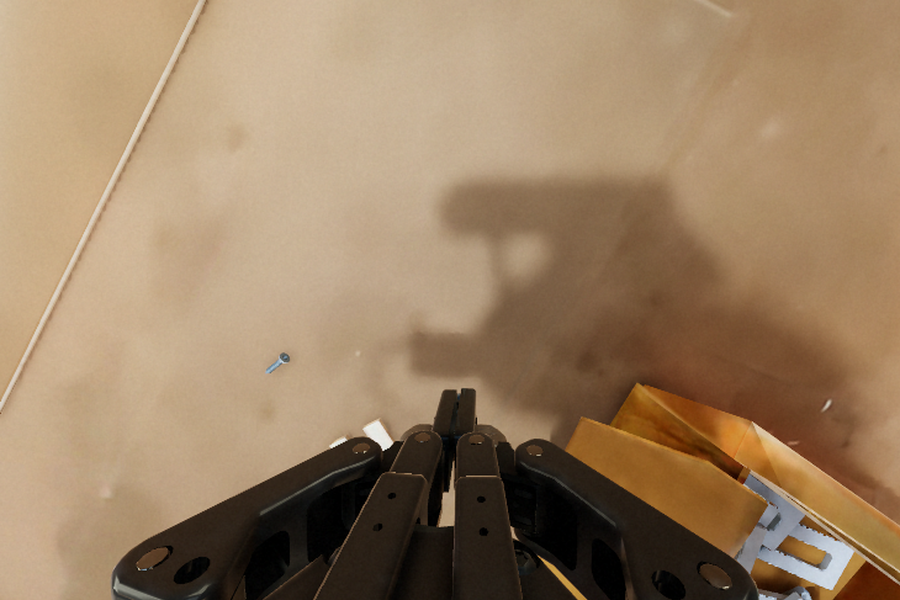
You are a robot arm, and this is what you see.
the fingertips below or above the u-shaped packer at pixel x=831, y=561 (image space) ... above
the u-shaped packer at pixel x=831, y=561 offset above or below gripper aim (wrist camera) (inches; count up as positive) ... -4.5
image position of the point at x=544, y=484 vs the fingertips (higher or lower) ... lower
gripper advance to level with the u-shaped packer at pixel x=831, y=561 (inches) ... 1.9
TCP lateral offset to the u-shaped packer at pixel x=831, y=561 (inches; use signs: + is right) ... 8.6
